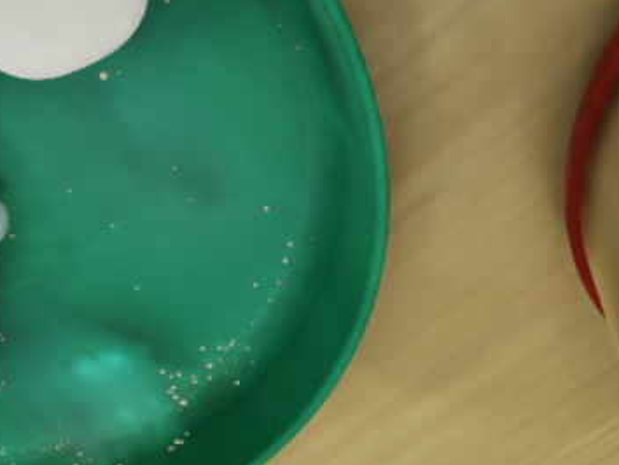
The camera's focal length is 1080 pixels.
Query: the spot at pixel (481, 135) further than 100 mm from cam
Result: Yes.
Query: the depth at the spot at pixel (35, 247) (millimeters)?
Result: 201
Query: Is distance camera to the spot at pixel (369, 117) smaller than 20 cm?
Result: Yes.
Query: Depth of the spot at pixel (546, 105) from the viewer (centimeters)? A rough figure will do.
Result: 19
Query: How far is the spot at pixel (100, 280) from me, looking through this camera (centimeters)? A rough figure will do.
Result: 21
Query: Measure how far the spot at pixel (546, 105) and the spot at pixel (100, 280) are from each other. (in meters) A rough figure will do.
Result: 0.09
